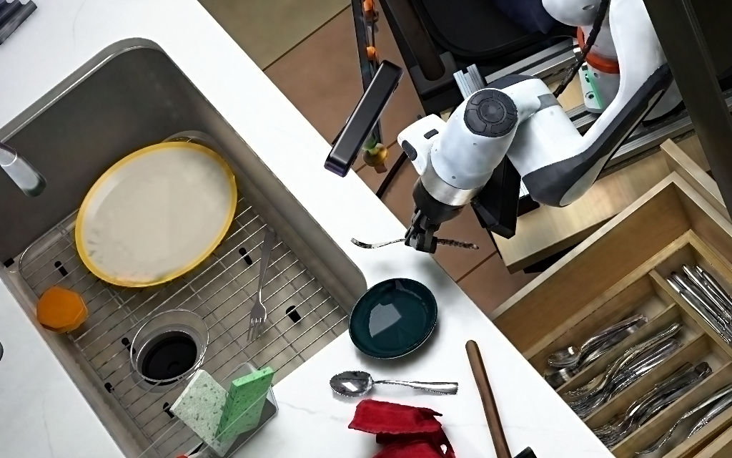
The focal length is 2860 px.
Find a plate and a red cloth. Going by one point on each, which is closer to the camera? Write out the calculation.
Plate: at (124, 228), depth ≈ 449.3 cm
Red cloth: at (399, 424), depth ≈ 379.2 cm
Compare the depths: 379.2 < 449.3
Closer: red cloth
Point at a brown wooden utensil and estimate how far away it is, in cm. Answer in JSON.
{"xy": [480, 374], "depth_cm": 384.0}
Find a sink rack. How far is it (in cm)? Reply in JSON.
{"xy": [109, 388], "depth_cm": 433.2}
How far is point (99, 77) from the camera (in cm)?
446.0
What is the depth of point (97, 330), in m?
4.45
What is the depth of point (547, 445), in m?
3.76
